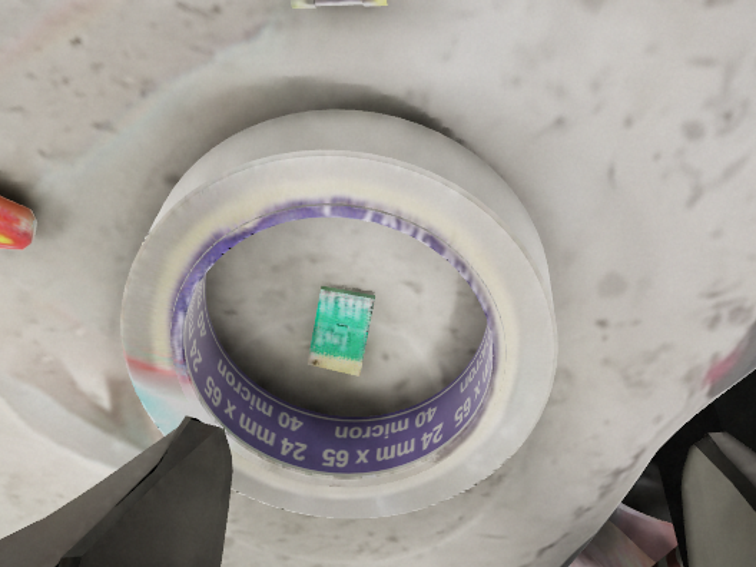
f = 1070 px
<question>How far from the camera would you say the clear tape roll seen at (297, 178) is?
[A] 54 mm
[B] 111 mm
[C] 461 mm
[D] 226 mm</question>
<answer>[D]</answer>
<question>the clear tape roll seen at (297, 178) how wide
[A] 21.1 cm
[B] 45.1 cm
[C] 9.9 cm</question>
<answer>[C]</answer>
